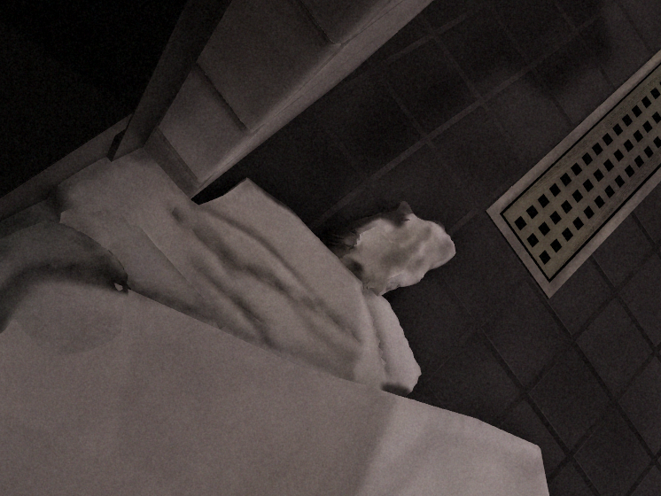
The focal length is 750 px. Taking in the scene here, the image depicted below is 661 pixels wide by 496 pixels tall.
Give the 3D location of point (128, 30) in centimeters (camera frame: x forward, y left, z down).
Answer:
(21.3, 5.7, -6.2)

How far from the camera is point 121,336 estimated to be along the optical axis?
1.063ft

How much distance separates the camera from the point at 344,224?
0.430 m

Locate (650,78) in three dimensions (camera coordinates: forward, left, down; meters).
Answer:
(0.542, -0.233, -0.124)

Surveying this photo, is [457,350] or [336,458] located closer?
[336,458]

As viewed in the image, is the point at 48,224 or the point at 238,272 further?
the point at 238,272

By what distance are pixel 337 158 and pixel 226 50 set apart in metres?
0.200

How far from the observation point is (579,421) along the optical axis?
0.474m

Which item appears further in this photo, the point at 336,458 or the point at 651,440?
the point at 651,440

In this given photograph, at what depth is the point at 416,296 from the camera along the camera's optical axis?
0.441 m

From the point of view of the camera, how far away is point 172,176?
0.353 metres

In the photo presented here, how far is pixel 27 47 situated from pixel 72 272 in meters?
0.118

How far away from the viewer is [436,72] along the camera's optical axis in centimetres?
47.1

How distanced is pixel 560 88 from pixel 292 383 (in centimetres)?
30.1

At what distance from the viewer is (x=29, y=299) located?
0.323 meters

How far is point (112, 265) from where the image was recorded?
32.9cm

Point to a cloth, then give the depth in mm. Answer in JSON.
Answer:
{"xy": [64, 274], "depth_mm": 330}

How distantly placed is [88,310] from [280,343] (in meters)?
0.089
